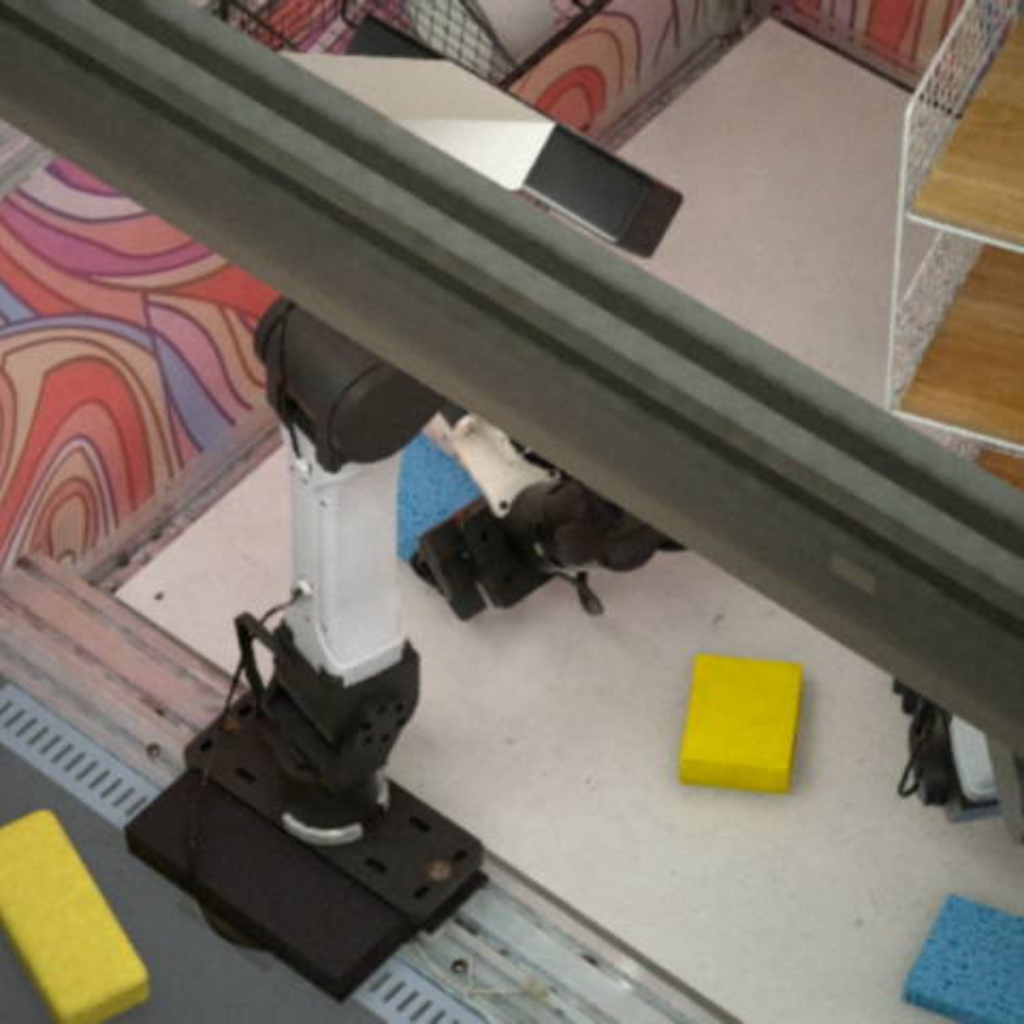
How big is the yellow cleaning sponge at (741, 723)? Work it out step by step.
Actual span ~ 6.9 cm
Opposite edges: (687, 717), (797, 730)
Span in the image = sqrt((797 - 687)**2 + (730 - 717)**2) = 111 px
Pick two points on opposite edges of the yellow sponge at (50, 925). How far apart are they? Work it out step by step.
Actual span ~ 6.3 cm
Opposite edges: (13, 947), (102, 896)
Span in the image = sqrt((102 - 13)**2 + (947 - 896)**2) = 103 px
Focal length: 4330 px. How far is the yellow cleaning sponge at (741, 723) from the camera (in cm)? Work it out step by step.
Depth = focal length * actual span / span in the image = 4330 * 6.9 / 111 = 269.2 cm
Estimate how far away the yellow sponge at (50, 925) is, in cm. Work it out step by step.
Depth = focal length * actual span / span in the image = 4330 * 6.3 / 103 = 264.8 cm
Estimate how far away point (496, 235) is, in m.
1.663
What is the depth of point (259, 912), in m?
2.640
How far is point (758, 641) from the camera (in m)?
2.780
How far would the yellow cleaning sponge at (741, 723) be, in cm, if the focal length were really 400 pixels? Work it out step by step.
Depth = focal length * actual span / span in the image = 400 * 6.9 / 111 = 24.9 cm
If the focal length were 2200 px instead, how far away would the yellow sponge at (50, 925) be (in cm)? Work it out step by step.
Depth = focal length * actual span / span in the image = 2200 * 6.3 / 103 = 134.6 cm
